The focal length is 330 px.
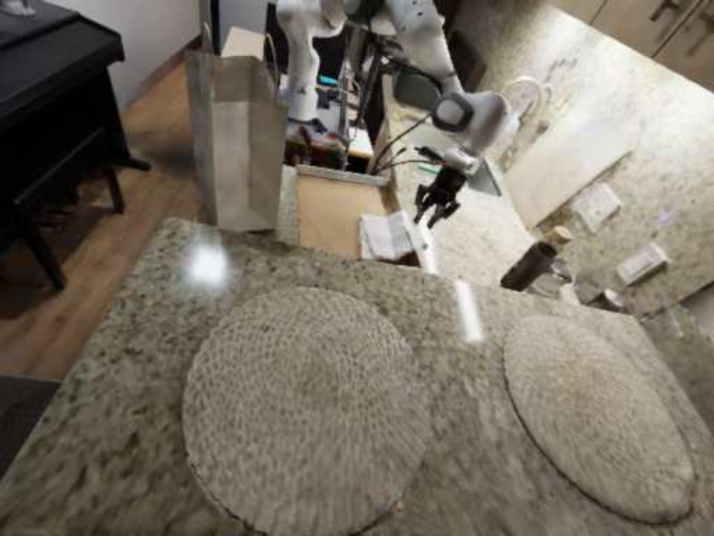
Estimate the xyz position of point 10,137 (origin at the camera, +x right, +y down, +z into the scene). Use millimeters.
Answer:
(-1372, -516, 1289)

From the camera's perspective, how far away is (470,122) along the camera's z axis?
0.775m

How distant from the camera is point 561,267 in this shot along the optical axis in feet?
3.337

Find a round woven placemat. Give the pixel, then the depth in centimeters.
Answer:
(572, 411), 61.6 centimeters

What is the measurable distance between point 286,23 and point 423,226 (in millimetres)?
791

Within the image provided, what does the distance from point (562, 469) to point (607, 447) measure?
12.4 centimetres

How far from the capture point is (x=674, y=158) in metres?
0.858

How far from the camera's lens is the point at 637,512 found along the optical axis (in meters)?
0.523

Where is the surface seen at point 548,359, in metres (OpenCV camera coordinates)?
(0.403, 0.192, 0.684)

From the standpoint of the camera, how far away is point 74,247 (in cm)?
160.9

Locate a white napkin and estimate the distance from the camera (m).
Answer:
[391, 244], 0.921 m

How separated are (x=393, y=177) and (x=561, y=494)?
1015 millimetres

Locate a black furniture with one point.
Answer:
(36, 159)

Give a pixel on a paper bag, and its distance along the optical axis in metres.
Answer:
[247, 154], 0.671 metres

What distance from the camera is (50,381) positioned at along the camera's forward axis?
1.227 meters

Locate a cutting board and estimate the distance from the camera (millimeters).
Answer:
[564, 175], 1159 millimeters

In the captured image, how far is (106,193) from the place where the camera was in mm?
1884

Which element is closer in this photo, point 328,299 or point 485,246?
point 328,299

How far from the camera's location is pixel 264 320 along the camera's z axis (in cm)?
55.8

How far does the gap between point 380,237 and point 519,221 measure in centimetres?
67.9

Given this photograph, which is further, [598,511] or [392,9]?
[392,9]

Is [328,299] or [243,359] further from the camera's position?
[328,299]
